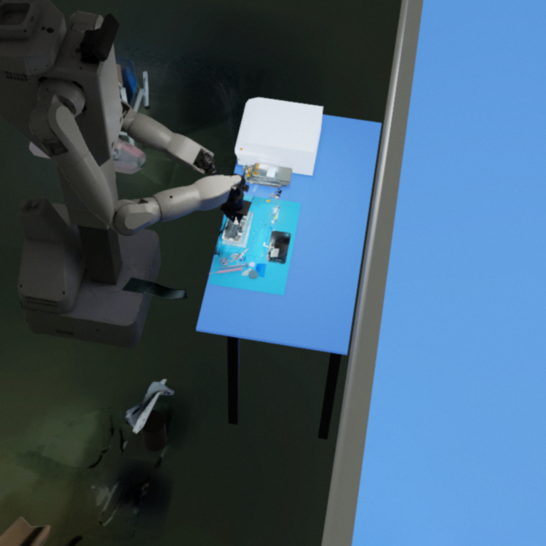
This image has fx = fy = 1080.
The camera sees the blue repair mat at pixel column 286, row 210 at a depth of 4.2 metres.
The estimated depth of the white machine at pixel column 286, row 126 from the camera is 4.2 metres.
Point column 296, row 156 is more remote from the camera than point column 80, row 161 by 0.6 metres.
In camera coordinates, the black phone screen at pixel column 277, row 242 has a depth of 4.1 metres.
